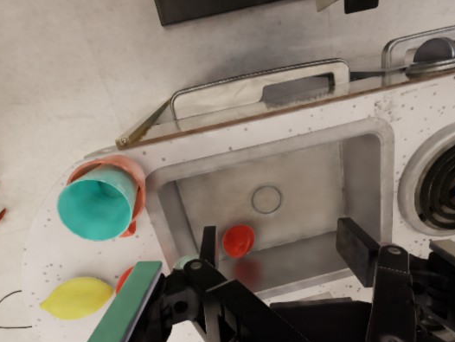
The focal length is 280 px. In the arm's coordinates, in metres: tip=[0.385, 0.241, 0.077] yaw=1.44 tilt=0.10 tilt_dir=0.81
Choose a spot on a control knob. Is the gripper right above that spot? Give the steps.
Control knob: at (442, 52)
Where the gripper would land: (236, 152)
Error right in the picture: about 0.221 m
Error up in the picture: about 0.096 m
Picture right, in the arm's axes = (cos(yaw), sin(yaw)) = (cos(1.44), sin(1.44)) = (0.130, 0.991)
Picture up, in the arm's axes = (-sin(yaw), cos(yaw)) = (-0.991, 0.130)
Move = error right * picture right + error up * picture up = 0.221 * (0.130, 0.991) + 0.096 * (-0.991, 0.130) = (-0.066, 0.231) m
New position = tip + move = (0.385, 0.241) + (-0.066, 0.231) = (0.319, 0.472) m
Distance to move = sqrt((-0.066)^2 + 0.231^2) = 0.240 m
Lined up (within 0.02 m)? 0.240 >= 0.02, so no
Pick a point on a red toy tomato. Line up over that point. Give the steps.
Red toy tomato: at (244, 240)
Where the gripper would land: (236, 152)
Error right in the picture: about 0.001 m
Error up in the picture: about -0.099 m
Picture right, in the arm's axes = (cos(yaw), sin(yaw)) = (cos(1.44), sin(1.44)) = (0.130, 0.991)
Picture up, in the arm's axes = (-sin(yaw), cos(yaw)) = (-0.991, 0.130)
Move = error right * picture right + error up * picture up = 0.001 * (0.130, 0.991) + (-0.099) * (-0.991, 0.130) = (0.098, -0.012) m
New position = tip + move = (0.385, 0.241) + (0.098, -0.012) = (0.483, 0.229) m
Distance to move = sqrt(0.098^2 + (-0.012)^2) = 0.099 m
Lined up before the move (within 0.02 m)? 0.099 >= 0.02, so no
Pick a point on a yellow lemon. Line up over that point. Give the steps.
Yellow lemon: at (63, 306)
Where the gripper would land: (236, 152)
Error right in the picture: about -0.178 m
Error up in the picture: about -0.103 m
Picture right, in the arm's axes = (cos(yaw), sin(yaw)) = (cos(1.44), sin(1.44)) = (0.130, 0.991)
Picture up, in the arm's axes = (-sin(yaw), cos(yaw)) = (-0.991, 0.130)
Move = error right * picture right + error up * picture up = -0.178 * (0.130, 0.991) + (-0.103) * (-0.991, 0.130) = (0.079, -0.190) m
New position = tip + move = (0.385, 0.241) + (0.079, -0.190) = (0.464, 0.051) m
Distance to move = sqrt(0.079^2 + (-0.190)^2) = 0.206 m
Lined up before the move (within 0.02 m)? 0.206 >= 0.02, so no
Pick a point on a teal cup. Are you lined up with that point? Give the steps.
Teal cup: at (104, 197)
Where the gripper would land: (236, 152)
Error right in the picture: about -0.129 m
Error up in the picture: about -0.010 m
Picture right, in the arm's axes = (cos(yaw), sin(yaw)) = (cos(1.44), sin(1.44)) = (0.130, 0.991)
Picture up, in the arm's axes = (-sin(yaw), cos(yaw)) = (-0.991, 0.130)
Move = error right * picture right + error up * picture up = -0.129 * (0.130, 0.991) + (-0.010) * (-0.991, 0.130) = (-0.007, -0.129) m
New position = tip + move = (0.385, 0.241) + (-0.007, -0.129) = (0.378, 0.112) m
Distance to move = sqrt((-0.007)^2 + (-0.129)^2) = 0.129 m
Lined up (within 0.02 m)? 0.129 >= 0.02, so no
